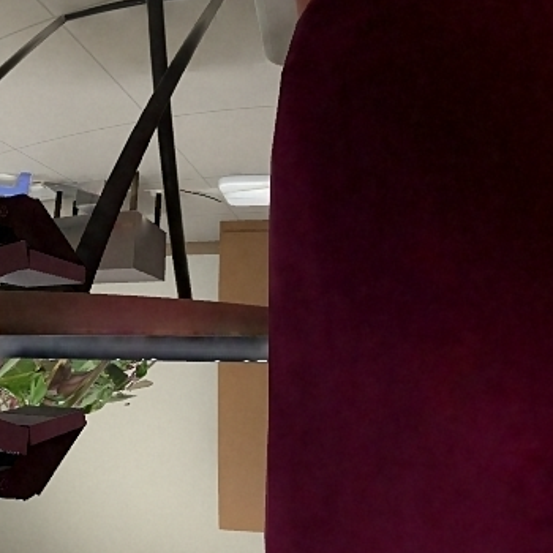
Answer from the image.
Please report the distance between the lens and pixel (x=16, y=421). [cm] 11.9 cm or so.
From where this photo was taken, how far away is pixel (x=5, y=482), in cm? Roughly 9.7 cm.
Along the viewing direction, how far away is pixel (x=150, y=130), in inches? Roughly 16.9 in from the viewpoint.
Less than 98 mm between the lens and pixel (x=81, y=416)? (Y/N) N
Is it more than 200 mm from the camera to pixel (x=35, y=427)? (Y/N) N
